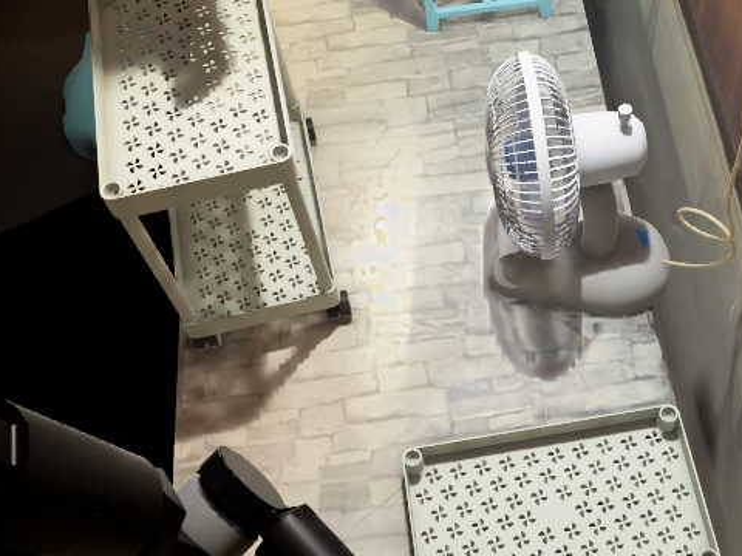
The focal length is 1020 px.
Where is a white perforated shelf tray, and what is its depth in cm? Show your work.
Location: (469, 448)
Edges: (409, 517), (698, 479)
Size in the image = √((698 - 409)² + (517 - 479)²) = 291 px
Real size ≈ 26.9 cm
Distance from the camera = focal length × real size / size in the image = 1020 × 26.9 / 291 = 94.3 cm
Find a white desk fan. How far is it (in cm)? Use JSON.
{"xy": [629, 260], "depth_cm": 102.2}
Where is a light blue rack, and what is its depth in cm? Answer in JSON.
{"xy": [430, 11], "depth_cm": 122.4}
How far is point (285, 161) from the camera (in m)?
0.822
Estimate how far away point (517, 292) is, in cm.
104.9
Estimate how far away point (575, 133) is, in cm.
92.5
